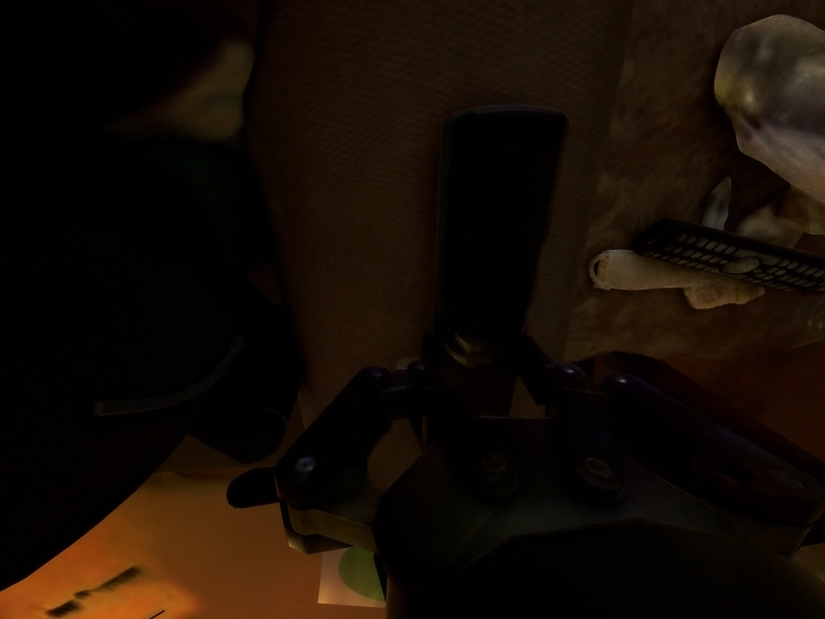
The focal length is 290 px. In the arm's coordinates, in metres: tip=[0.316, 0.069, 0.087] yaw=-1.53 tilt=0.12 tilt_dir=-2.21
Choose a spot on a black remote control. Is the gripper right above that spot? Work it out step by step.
Black remote control: at (769, 272)
Going straight down, the gripper lands at: (468, 337)
Gap right in the picture ≈ 0.334 m
Gap up in the picture ≈ 0.009 m
Picture right, in the arm's axes = (cos(yaw), sin(yaw)) = (cos(-1.53), sin(-1.53)) = (0.041, -0.999)
Picture up, in the arm's axes = (-sin(yaw), cos(yaw)) = (0.999, 0.041)
Move = gap right · picture right + gap up · picture up = 0.334 · (0.041, -0.999) + 0.009 · (0.999, 0.041) = (0.023, -0.333) m
New position = tip + move = (0.316, 0.069) + (0.023, -0.333) = (0.339, -0.264) m
Length of the move = √(0.023² + (-0.333)²) = 0.334 m
Lined up (within 0.02 m)? 0.334 ≥ 0.02, so no
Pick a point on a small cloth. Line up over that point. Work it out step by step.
Small cloth: at (710, 288)
Going straight down, the gripper lands at: (468, 337)
Gap right in the picture ≈ 0.316 m
Gap up in the picture ≈ -0.020 m (measured in the arm's xy plane; from this camera angle, the point appears above the landing spot)
Picture right, in the arm's axes = (cos(yaw), sin(yaw)) = (cos(-1.53), sin(-1.53)) = (0.041, -0.999)
Picture up, in the arm's axes = (-sin(yaw), cos(yaw)) = (0.999, 0.041)
Move = gap right · picture right + gap up · picture up = 0.316 · (0.041, -0.999) + (-0.020) · (0.999, 0.041) = (-0.007, -0.317) m
New position = tip + move = (0.316, 0.069) + (-0.007, -0.317) = (0.309, -0.248) m
Length of the move = √((-0.007)² + (-0.317)²) = 0.317 m
Already lined up (within 0.02 m)? 0.317 ≥ 0.02, so no
